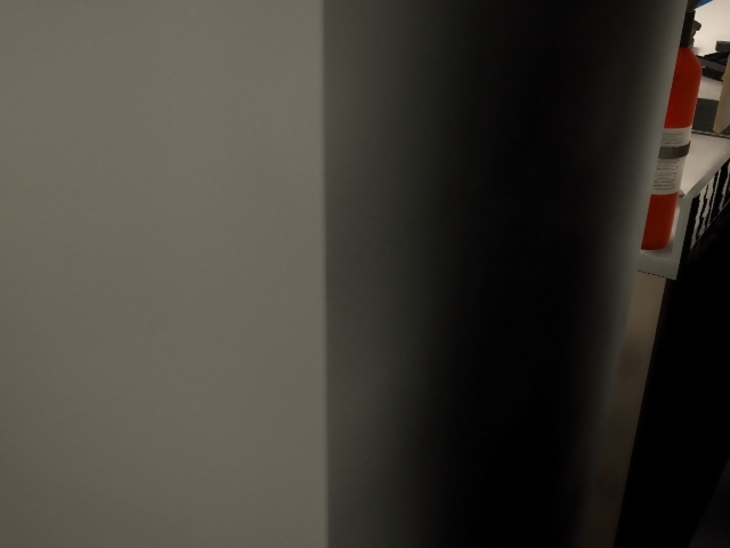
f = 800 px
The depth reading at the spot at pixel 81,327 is 67 cm.
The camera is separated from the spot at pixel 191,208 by 53 cm.
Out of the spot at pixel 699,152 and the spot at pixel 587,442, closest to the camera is the spot at pixel 587,442.
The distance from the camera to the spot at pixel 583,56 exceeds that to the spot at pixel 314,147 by 30 cm.
